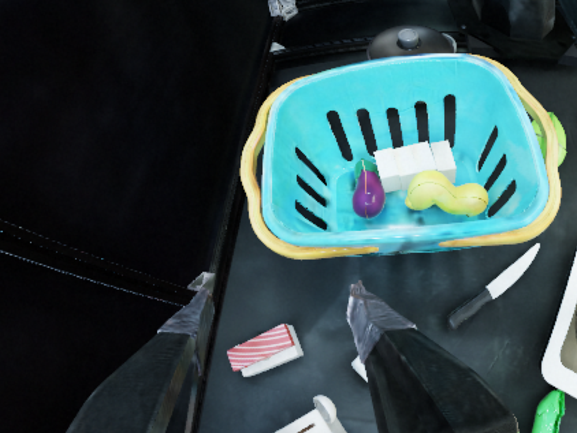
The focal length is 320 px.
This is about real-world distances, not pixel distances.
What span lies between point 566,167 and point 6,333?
595 mm

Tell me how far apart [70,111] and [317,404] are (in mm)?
330

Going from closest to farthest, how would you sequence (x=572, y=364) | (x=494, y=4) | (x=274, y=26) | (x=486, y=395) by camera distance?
(x=486, y=395), (x=572, y=364), (x=494, y=4), (x=274, y=26)

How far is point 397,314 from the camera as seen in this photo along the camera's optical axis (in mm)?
105

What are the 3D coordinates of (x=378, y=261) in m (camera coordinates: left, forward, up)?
(-0.100, 0.349, -0.048)

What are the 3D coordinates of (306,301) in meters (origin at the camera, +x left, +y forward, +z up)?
(-0.022, 0.361, -0.096)

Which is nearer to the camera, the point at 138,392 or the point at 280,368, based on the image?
the point at 138,392

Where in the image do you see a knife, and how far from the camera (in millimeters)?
[454, 320], 283 millimeters

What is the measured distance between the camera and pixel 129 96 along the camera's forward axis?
0.945 feet

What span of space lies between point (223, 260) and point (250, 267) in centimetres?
3.6

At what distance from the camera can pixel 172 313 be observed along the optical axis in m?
0.346

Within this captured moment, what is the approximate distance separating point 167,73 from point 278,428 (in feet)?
1.413

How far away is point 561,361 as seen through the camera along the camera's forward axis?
0.206 meters

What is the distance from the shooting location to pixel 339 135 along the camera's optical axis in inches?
17.06

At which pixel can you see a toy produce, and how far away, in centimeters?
(436,191), 30.4 centimeters

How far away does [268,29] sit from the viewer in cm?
59.0

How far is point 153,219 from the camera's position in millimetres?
324

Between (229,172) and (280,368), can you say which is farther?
(229,172)

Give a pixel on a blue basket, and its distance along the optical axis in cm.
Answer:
[387,232], 21.9 cm

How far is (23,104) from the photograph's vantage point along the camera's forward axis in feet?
0.606

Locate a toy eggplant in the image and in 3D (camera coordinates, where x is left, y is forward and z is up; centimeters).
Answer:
(371,194), at (-8.9, 34.1, 2.4)
